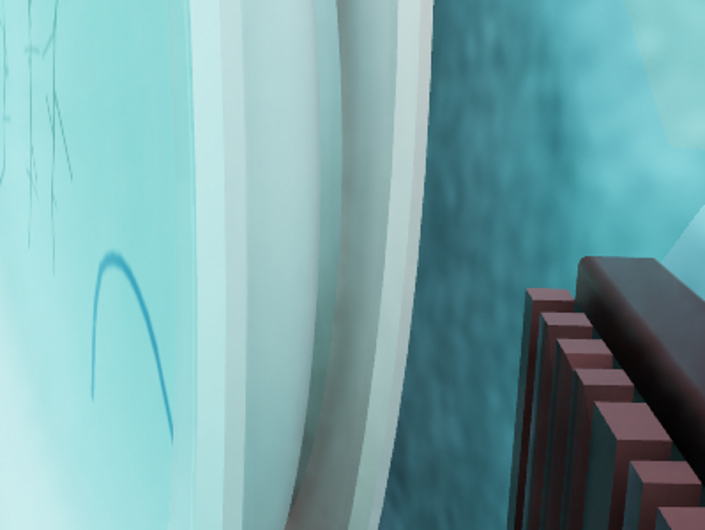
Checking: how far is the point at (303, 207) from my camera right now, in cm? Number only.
11.5

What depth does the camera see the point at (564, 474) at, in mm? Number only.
68

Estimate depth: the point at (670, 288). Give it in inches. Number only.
2.9

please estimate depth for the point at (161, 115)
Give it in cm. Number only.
16.4

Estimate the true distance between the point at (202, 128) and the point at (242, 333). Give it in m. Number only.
0.011

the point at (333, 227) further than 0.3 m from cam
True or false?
False

